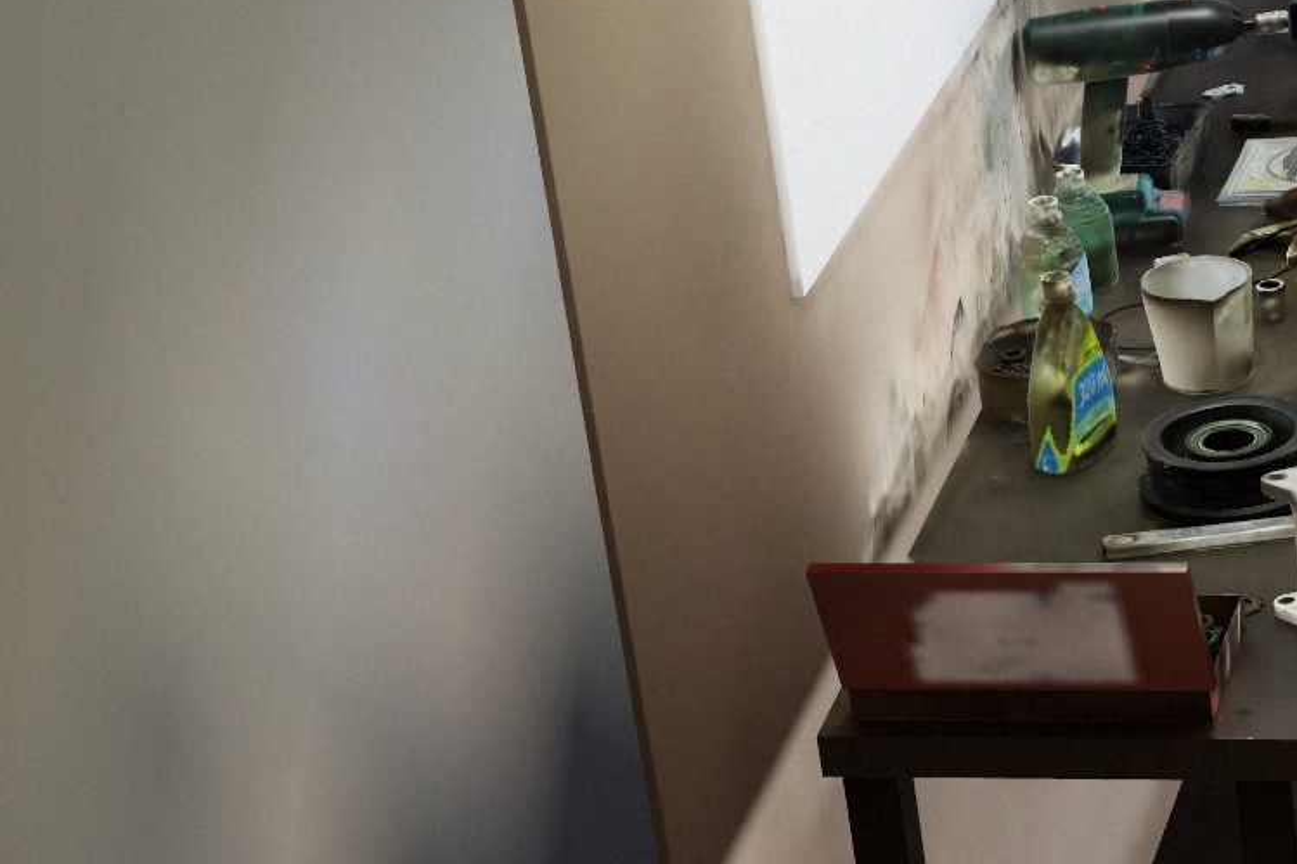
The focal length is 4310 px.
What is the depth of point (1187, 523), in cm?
321.8
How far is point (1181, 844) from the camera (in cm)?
402.4
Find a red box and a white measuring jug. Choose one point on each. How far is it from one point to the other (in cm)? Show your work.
Red box: at (968, 648), depth ≈ 294.0 cm
White measuring jug: at (1202, 328), depth ≈ 341.7 cm
Gap in the image plane ≈ 29.1 cm
Depth gap = 341.7 - 294.0 = 47.7 cm
Total distance = sqrt(gap in the image plane^2 + depth gap^2) = sqrt(29.1^2 + 47.7^2) = 55.9 cm
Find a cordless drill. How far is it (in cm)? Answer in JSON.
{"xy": [1185, 30], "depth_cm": 367.3}
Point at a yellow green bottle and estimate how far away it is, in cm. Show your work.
Location: (1083, 395)
Opposite edges: (1056, 271), (1078, 470)
Apparent span = sqrt((1078 - 1056)^2 + (470 - 271)^2) = 200 px
Actual span ≈ 15.5 cm
Depth = focal length * actual span / apparent span = 4310 * 15.5 / 200 = 334.0 cm
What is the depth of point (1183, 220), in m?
3.746
